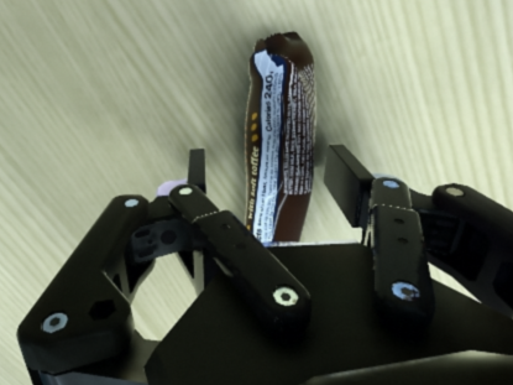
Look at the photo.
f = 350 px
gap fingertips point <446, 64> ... 9.4 centimeters
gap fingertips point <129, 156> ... 6.8 centimeters
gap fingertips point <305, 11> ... 7.0 centimeters
